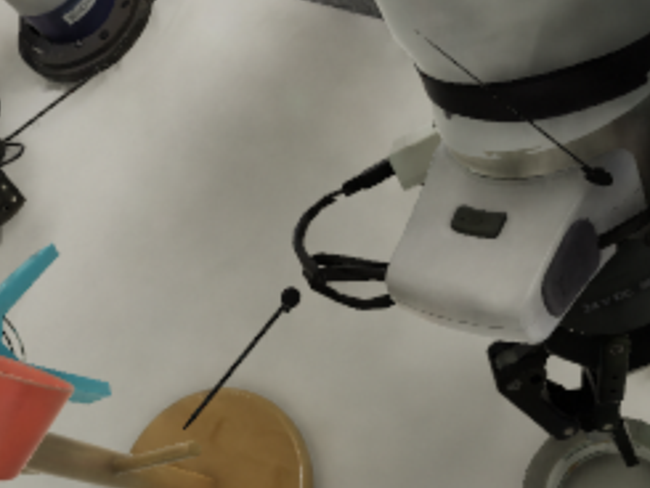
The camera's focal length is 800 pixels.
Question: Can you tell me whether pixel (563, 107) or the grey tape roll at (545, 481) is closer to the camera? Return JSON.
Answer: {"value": "pixel (563, 107)"}

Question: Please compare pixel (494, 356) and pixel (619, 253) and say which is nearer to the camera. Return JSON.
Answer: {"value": "pixel (619, 253)"}

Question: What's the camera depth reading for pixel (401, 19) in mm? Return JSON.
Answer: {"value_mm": 248}

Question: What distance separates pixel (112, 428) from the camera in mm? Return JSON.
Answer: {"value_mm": 650}

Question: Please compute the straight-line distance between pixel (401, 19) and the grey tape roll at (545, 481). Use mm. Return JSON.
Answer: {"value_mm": 307}

